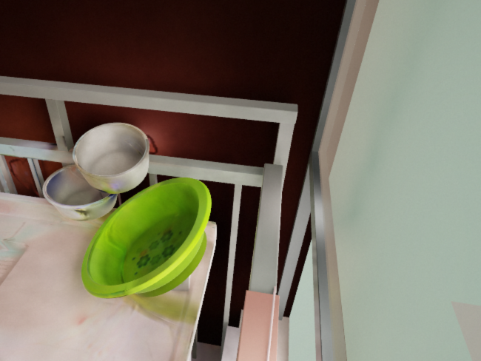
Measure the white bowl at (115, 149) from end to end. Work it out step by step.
Real span: about 19.5 cm
Endpoints: (73, 158), (148, 158)
Apparent span = 148 - 73 = 75 px
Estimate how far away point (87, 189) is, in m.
1.194
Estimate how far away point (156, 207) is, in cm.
106.3
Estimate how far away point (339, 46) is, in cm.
90.3
